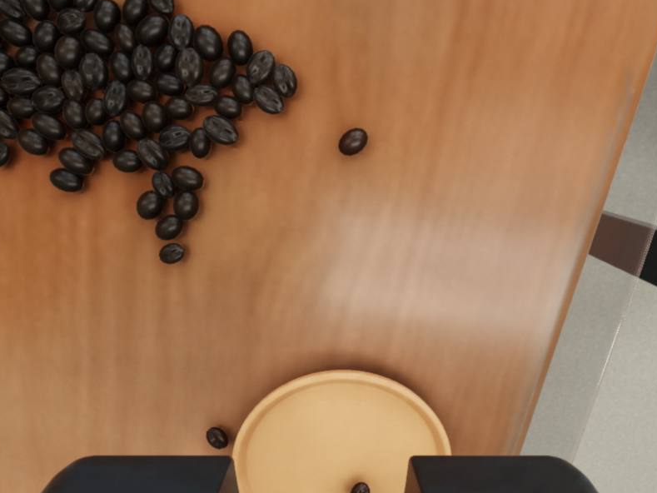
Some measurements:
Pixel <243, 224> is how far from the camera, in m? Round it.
0.14
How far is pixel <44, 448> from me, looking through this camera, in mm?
159
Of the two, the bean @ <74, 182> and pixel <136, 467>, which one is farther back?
bean @ <74, 182>
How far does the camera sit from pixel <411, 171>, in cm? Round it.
13
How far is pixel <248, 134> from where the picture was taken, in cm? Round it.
13
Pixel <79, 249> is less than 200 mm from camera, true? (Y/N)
Y
